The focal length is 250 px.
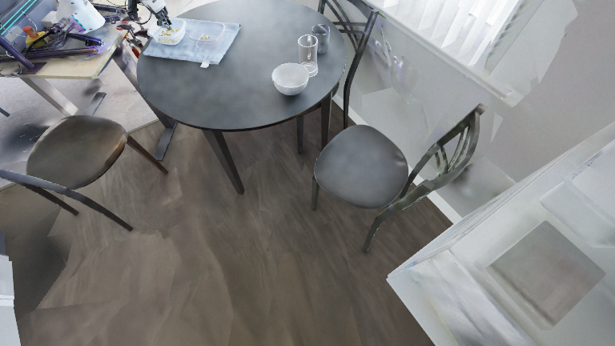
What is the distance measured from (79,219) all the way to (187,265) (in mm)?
828

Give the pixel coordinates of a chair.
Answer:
(360, 179)

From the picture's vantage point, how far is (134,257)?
1542 mm

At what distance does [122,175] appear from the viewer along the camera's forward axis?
1828 mm

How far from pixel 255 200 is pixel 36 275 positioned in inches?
52.28

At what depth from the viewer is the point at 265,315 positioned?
1.380m

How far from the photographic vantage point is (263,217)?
165.6 centimetres

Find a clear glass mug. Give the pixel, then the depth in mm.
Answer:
(310,58), 1141 mm

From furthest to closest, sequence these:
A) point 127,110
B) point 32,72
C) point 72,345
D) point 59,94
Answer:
point 127,110, point 59,94, point 72,345, point 32,72

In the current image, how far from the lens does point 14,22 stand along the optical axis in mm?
1277

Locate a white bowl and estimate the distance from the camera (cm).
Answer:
(293, 79), 119.7 cm

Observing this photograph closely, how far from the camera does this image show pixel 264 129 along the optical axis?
2.016 meters

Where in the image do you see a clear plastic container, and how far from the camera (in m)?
(178, 25), 1.382 m

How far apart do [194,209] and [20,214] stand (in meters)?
1.153

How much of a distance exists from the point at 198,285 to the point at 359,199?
3.442 feet

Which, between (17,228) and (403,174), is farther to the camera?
(17,228)

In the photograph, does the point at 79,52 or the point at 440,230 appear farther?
the point at 440,230

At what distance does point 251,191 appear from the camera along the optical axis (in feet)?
5.736

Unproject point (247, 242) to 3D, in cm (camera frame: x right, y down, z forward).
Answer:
(-37.5, 42.9, 157.8)

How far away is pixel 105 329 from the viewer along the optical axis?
4.459ft

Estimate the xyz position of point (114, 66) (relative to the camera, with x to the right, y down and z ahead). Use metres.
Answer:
(-1.832, -1.005, 2.413)
